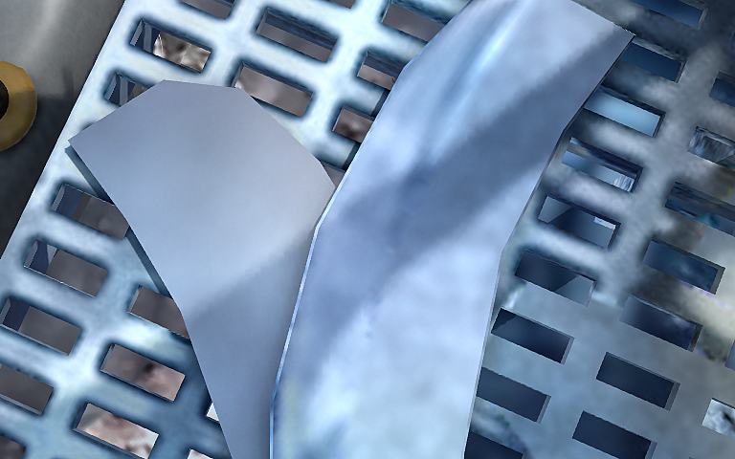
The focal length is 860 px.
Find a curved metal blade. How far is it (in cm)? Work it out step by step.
Pixel: (412, 302)
Edges: (334, 193), (502, 262)
Span in the image = √((502 − 334)² + (262 − 193)²) = 182 px
Physical span ≈ 5.6 cm
Distance = focal length × physical span ÷ span in the image = 860 × 5.6 ÷ 182 = 26.5 cm
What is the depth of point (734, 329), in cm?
27.2
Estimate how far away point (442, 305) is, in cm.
26.2
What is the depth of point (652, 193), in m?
0.276
